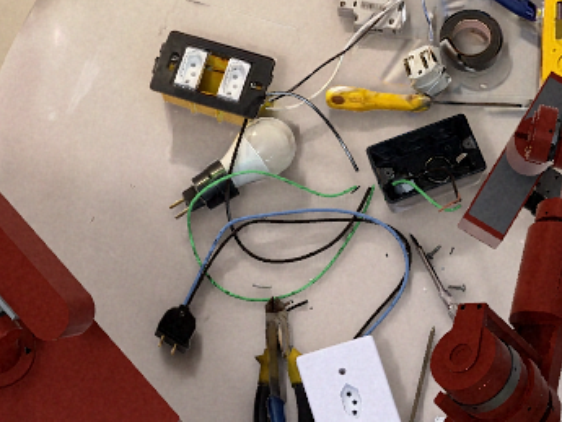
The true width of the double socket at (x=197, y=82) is 0.08 meters.
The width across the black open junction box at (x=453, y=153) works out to 0.11 meters.
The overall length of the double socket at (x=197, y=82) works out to 0.12 meters.
